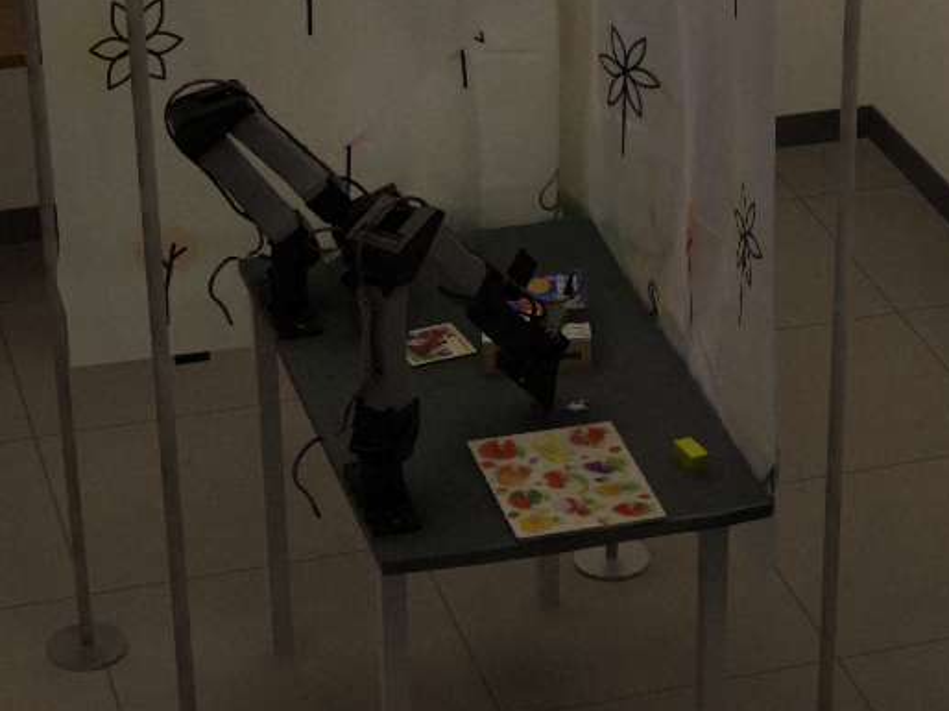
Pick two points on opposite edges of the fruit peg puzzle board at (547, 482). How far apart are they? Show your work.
Physical span ≈ 21.7 cm
Opposite edges: (491, 491), (638, 470)
Span in pixels = √((638 − 491)² + (491 − 470)²) = 148 px
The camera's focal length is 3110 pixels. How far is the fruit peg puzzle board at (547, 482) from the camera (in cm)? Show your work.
Distance from the camera = focal length × physical span / span in pixels = 3110 × 21.7 / 148 = 456.0 cm
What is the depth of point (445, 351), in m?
4.82
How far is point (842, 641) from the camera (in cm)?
548.1
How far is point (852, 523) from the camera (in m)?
5.84
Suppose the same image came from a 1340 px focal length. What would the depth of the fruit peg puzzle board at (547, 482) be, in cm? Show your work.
Distance from the camera = focal length × physical span / span in pixels = 1340 × 21.7 / 148 = 196.5 cm
